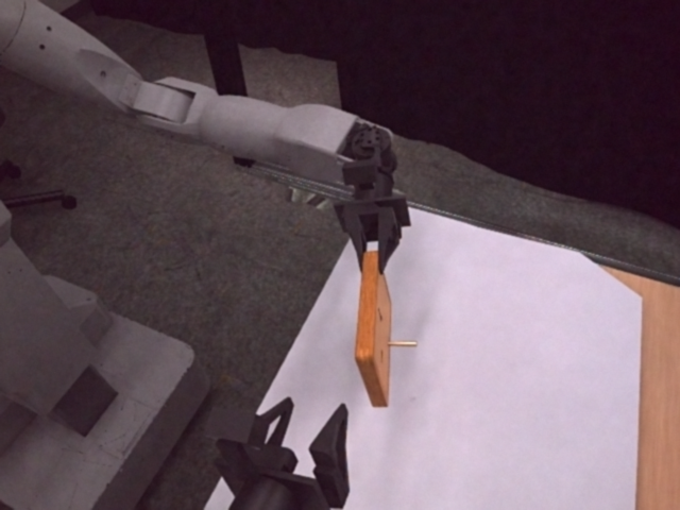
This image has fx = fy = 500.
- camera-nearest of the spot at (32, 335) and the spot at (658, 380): the spot at (658, 380)
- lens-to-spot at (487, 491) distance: 64.7 cm
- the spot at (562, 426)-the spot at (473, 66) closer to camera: the spot at (562, 426)
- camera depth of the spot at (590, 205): 198.3 cm
